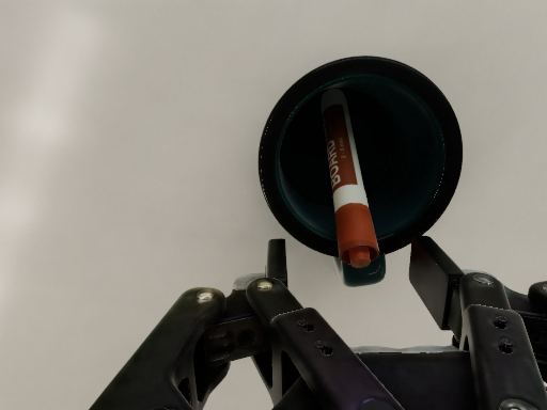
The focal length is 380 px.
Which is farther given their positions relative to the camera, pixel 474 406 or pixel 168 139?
pixel 168 139

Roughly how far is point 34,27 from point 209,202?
0.568 feet

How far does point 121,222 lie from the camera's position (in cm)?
30.1

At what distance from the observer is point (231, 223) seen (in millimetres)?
300

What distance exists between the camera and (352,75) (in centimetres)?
18.4

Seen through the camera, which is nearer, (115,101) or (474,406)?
(474,406)

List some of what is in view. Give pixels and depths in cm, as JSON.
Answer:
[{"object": "red marker", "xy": [340, 172], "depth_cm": 21.0}]

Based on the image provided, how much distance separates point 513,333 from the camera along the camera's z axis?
0.09 metres

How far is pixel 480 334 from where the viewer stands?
0.09 m

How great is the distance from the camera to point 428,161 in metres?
0.21

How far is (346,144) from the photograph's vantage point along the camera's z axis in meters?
0.22

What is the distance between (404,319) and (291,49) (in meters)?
0.23

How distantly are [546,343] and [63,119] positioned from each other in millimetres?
309

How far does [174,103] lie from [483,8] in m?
0.22

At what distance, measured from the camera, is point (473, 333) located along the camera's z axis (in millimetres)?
89

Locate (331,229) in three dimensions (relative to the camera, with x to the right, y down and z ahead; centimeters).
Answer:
(3.3, 1.4, 22.0)

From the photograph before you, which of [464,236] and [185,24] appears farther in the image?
[464,236]

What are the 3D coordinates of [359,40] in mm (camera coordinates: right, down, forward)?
(60, -115, 267)
